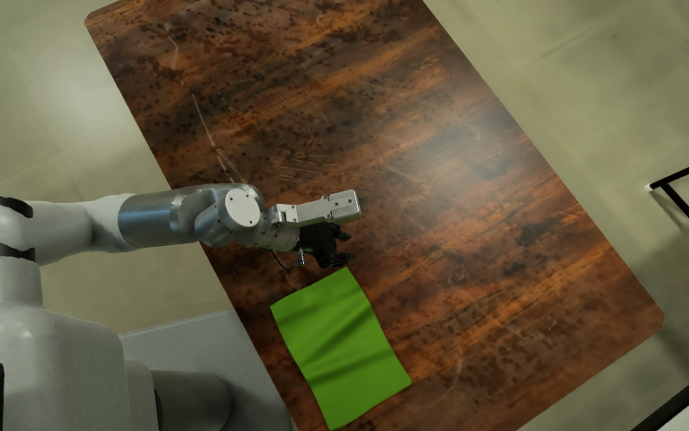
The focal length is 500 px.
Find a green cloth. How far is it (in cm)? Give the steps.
Location: (338, 335)
Endpoints: (306, 287), (371, 407)
Apparent size = √((371 − 306)² + (407 − 287)²) = 136 px
True size ≈ 24.9 cm
Depth = focal length × true size / apparent size = 500 × 24.9 / 136 = 91.5 cm
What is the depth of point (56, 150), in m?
1.824
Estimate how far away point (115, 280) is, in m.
1.683
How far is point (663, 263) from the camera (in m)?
1.765
